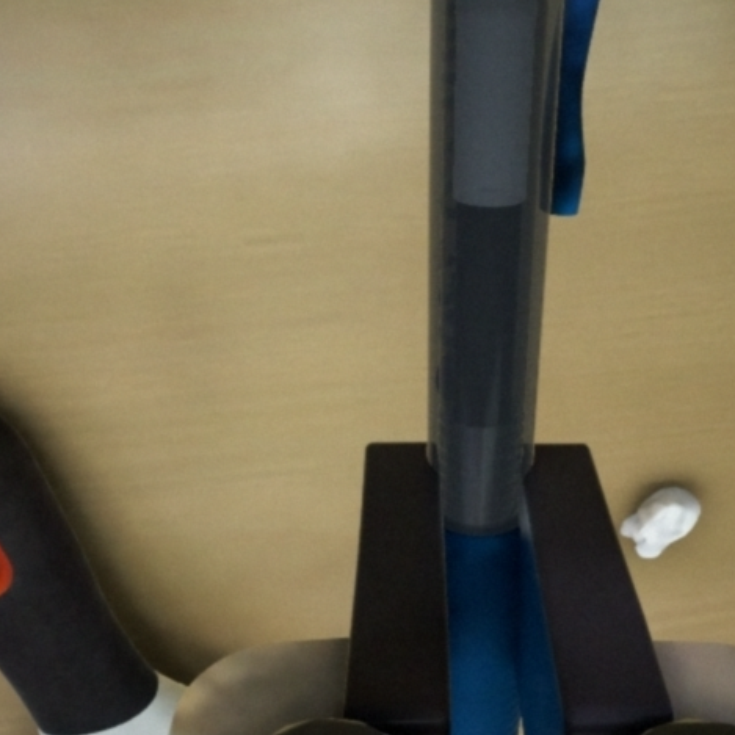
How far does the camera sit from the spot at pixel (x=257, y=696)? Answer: Roughly 6.6 cm.
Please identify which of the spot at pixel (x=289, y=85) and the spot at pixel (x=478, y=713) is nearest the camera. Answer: The spot at pixel (x=478, y=713) is nearer the lens.
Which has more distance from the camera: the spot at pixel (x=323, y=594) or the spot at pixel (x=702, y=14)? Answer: the spot at pixel (x=323, y=594)
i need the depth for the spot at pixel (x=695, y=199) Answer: The camera is 21.2 cm from the spot at pixel (x=695, y=199).
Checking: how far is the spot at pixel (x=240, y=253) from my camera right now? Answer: 21.4 cm or so.
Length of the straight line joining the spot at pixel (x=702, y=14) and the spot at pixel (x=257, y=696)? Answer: Approximately 16.9 cm.
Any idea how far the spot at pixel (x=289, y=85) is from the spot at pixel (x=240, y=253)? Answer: They're about 4.0 cm apart.
